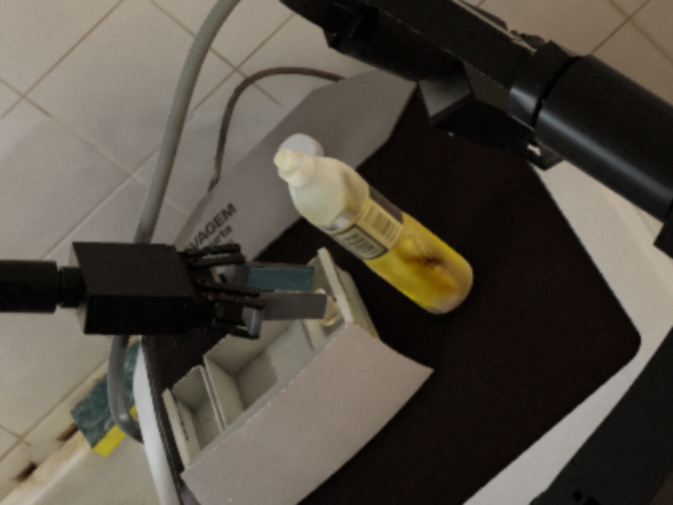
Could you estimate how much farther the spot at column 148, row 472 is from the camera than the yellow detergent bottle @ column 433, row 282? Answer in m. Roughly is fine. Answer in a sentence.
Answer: Along the viewing axis, the spot at column 148, row 472 lies beyond the yellow detergent bottle @ column 433, row 282 by 0.5 m.
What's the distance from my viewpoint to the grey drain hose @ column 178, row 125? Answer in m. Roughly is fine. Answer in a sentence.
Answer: The z-distance from the camera to the grey drain hose @ column 178, row 125 is 2.5 m.
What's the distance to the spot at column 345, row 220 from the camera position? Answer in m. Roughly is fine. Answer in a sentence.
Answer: From the viewpoint of this photo, the spot at column 345, row 220 is 2.2 m away.
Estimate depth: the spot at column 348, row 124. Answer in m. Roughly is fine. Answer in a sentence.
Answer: In camera coordinates, the spot at column 348, row 124 has a depth of 2.5 m.
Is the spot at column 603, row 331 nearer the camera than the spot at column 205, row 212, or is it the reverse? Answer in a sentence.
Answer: In the depth comparison of the spot at column 603, row 331 and the spot at column 205, row 212, the closer one is the spot at column 603, row 331.
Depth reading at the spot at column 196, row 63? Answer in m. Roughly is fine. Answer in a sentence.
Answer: The camera sees the spot at column 196, row 63 at a depth of 2.4 m.
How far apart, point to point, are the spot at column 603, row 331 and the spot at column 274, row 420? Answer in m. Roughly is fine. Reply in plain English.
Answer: Straight-line distance, the spot at column 603, row 331 to the spot at column 274, row 420: 0.3 m.
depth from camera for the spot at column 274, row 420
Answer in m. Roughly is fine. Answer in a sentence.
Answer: The photo places the spot at column 274, row 420 at a depth of 2.3 m.
